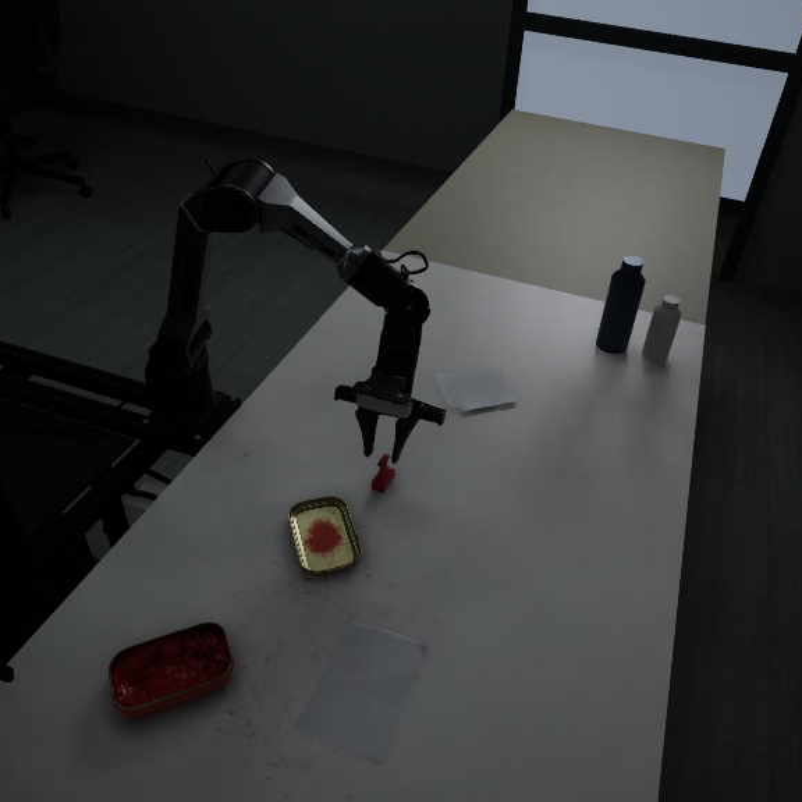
Measured across, the paper at (357, 696) comes to 0.103 m.
The width across the tin lid works out to 0.087 m.
The red tin at (132, 669) is approximately 0.085 m in width.
Measured along its longest side, the paper at (357, 696) is about 0.150 m.
The camera sees the paper at (357, 696) at a depth of 0.859 m.
